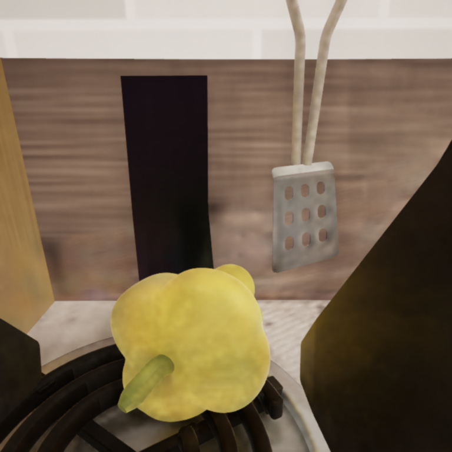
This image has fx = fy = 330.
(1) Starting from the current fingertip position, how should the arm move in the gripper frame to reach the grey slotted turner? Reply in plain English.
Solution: The fingertips need to go 4.3 cm right, 2.0 cm up and 4.2 cm forward.
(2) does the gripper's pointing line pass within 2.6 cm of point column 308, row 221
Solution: no
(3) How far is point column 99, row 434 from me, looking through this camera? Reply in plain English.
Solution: Depth: 11.0 cm.
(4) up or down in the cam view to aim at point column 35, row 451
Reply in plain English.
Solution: The gripper should go down.
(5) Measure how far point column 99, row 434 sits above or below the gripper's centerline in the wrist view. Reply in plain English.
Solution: Just 3.3 cm down.
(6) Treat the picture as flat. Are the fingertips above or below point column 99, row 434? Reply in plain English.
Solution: In the picture, the fingertips are above point column 99, row 434.
